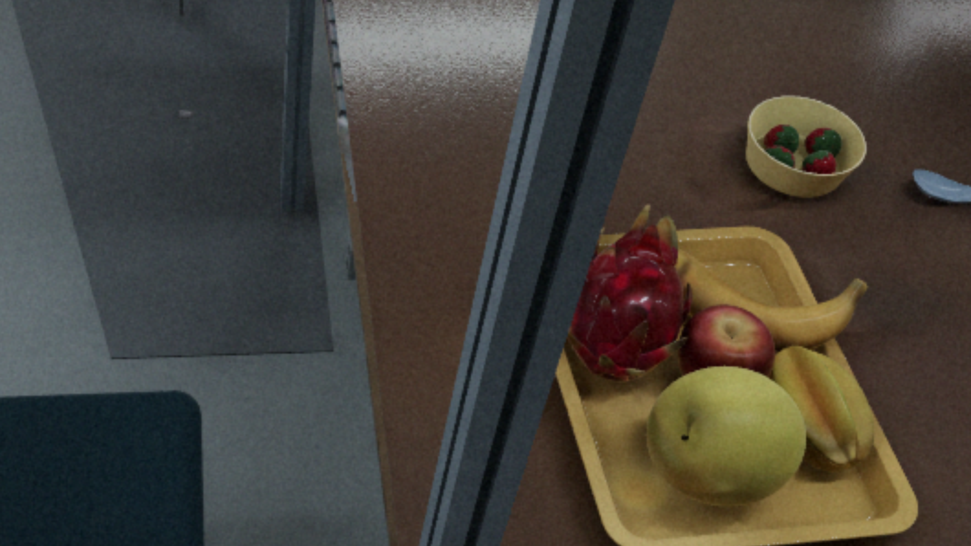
<question>How wide is the large yellow-green fruit at [730, 431], so I know how far to open the claw?</question>
<answer>12.1 cm</answer>
<question>depth from camera for the large yellow-green fruit at [730, 431]</question>
<answer>95.0 cm</answer>
<question>How far into the scene is the red dragon fruit at [634, 288], counting from the camera?</question>
<answer>105.9 cm</answer>
